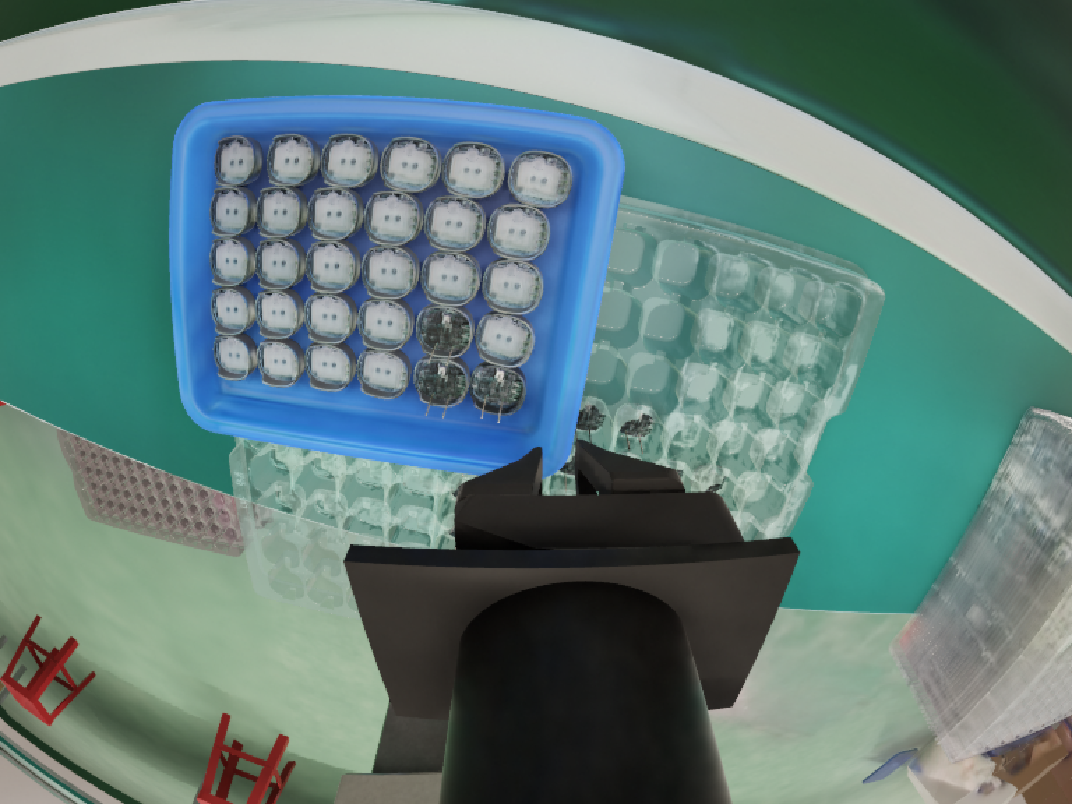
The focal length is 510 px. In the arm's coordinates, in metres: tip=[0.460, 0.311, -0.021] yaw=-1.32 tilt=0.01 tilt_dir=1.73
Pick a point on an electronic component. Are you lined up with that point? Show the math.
Electronic component: at (496, 384)
Going straight down, the gripper lands at: (556, 415)
Error right in the picture ≈ -0.029 m
Error up in the picture ≈ 0.011 m
Picture right, in the arm's axes = (cos(yaw), sin(yaw)) = (cos(-1.32), sin(-1.32)) = (0.248, -0.969)
Picture up, in the arm's axes = (-sin(yaw), cos(yaw)) = (0.969, 0.248)
Move = error right · picture right + error up · picture up = -0.029 · (0.248, -0.969) + 0.011 · (0.969, 0.248) = (0.003, 0.031) m
Goal = tip + move = (0.460, 0.311) + (0.003, 0.031) = (0.463, 0.342) m
Length of the move = √(0.003² + 0.031²) = 0.031 m
Lined up (within 0.02 m)? 0.031 ≥ 0.02, so no
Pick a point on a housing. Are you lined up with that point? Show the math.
Housing: at (289, 355)
Going straight down, the gripper lands at: (556, 415)
Error right in the picture ≈ -0.139 m
Error up in the picture ≈ 0.028 m
Picture right, in the arm's axes = (cos(yaw), sin(yaw)) = (cos(-1.32), sin(-1.32)) = (0.248, -0.969)
Picture up, in the arm's axes = (-sin(yaw), cos(yaw)) = (0.969, 0.248)
Move = error right · picture right + error up · picture up = -0.139 · (0.248, -0.969) + 0.028 · (0.969, 0.248) = (-0.007, 0.142) m
Goal = tip + move = (0.460, 0.311) + (-0.007, 0.142) = (0.453, 0.453) m
Length of the move = √((-0.007)² + 0.142²) = 0.142 m
Lined up (within 0.02 m)? 0.142 ≥ 0.02, so no
